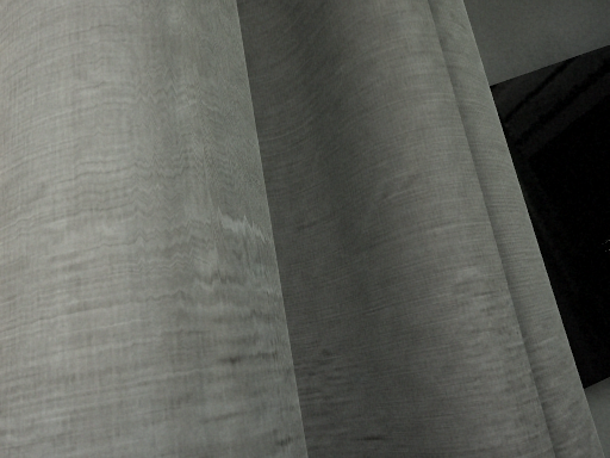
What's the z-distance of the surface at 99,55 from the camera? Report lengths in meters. Around 0.13 meters
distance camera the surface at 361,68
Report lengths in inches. Around 10 inches
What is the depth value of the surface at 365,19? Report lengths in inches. Around 11 inches
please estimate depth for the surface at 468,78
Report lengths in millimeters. Around 284 millimeters
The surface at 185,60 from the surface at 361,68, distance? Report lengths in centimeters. Around 15 centimeters
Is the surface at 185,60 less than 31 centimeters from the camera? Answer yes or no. Yes
